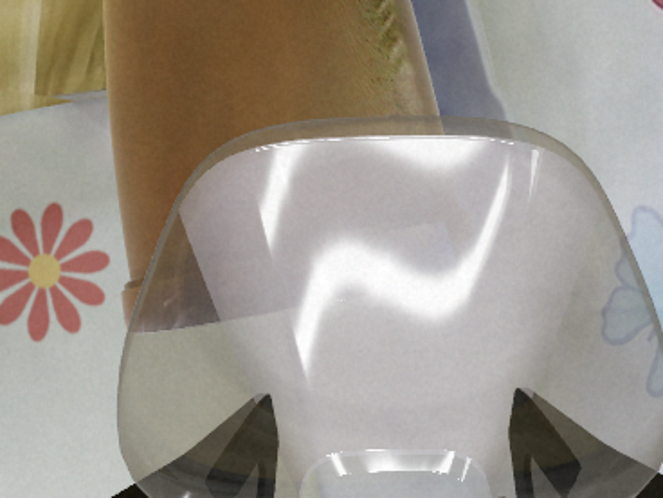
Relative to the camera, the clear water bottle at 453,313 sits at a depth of 2 inches.
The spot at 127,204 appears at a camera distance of 12 inches.
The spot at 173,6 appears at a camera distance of 11 inches.
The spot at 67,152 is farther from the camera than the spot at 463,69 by 7 inches.
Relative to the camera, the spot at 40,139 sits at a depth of 23 inches.
